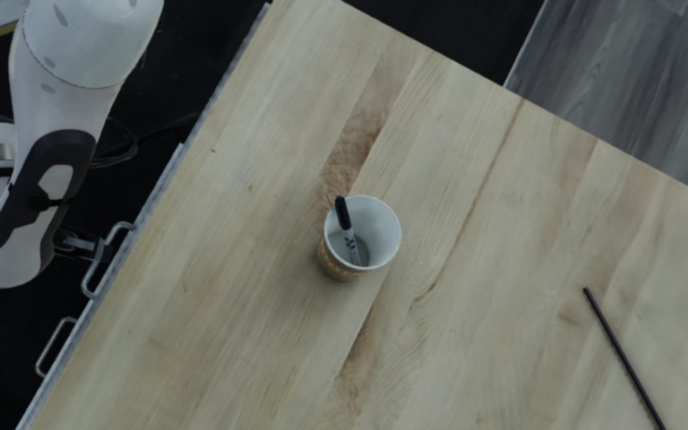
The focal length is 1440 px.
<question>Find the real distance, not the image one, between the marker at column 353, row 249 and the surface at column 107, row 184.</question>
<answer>Straight line: 1.04 m.</answer>
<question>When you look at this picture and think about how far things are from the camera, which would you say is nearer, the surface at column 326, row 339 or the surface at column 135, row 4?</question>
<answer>The surface at column 135, row 4.</answer>
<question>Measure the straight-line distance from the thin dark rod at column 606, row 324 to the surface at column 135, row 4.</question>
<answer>I'd say 0.78 m.</answer>
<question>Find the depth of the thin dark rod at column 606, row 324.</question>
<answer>The thin dark rod at column 606, row 324 sits about 1.76 m away.</answer>
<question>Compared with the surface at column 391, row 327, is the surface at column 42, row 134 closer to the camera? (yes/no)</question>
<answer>Yes</answer>
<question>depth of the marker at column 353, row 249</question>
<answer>That's 1.66 m.</answer>
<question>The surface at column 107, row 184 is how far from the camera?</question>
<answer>About 2.61 m.</answer>
